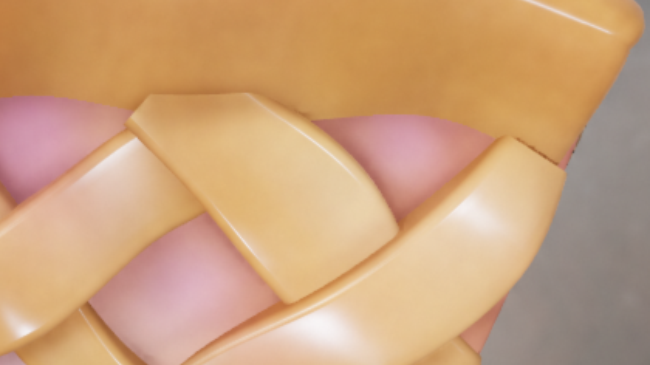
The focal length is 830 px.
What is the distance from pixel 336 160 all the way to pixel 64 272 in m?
0.019

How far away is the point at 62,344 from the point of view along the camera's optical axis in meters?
0.054

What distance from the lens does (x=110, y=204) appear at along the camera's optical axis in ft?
0.171

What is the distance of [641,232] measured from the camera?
0.166m

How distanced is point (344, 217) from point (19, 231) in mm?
21

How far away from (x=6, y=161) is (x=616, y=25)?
0.124ft

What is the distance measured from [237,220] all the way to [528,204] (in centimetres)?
1.9

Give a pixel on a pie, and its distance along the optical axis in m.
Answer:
[358, 167], 0.053 m

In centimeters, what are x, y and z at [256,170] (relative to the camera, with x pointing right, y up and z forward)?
(-0.4, 0.1, 5.2)

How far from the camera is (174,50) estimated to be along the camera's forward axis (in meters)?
0.049

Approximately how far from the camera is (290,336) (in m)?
0.055

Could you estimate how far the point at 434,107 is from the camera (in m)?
0.055

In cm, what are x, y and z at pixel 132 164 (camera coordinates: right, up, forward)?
(-1.2, 0.1, 5.3)

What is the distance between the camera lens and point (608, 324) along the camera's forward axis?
16.5 cm

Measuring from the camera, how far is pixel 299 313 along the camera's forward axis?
5.4 cm
